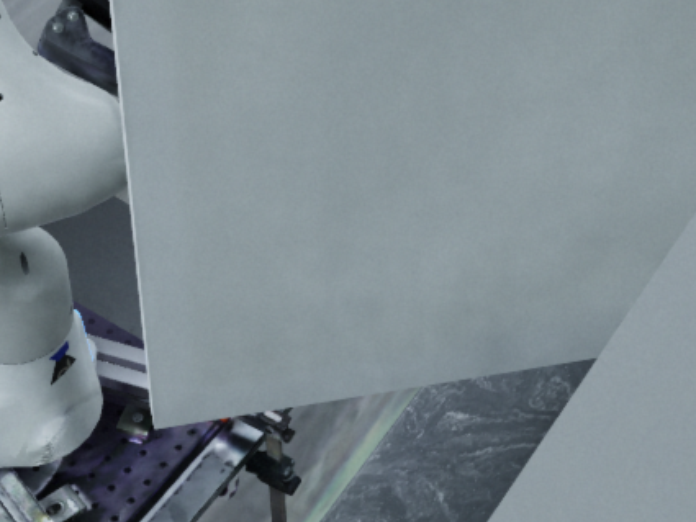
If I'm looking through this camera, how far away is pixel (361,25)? 67.7 cm
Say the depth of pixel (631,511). 25.1 cm
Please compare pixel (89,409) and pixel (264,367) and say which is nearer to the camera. pixel (264,367)
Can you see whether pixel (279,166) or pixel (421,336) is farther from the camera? pixel (421,336)
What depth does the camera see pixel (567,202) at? 80.2 cm
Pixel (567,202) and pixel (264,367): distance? 19.3 cm
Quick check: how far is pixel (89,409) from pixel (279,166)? 78.3 cm
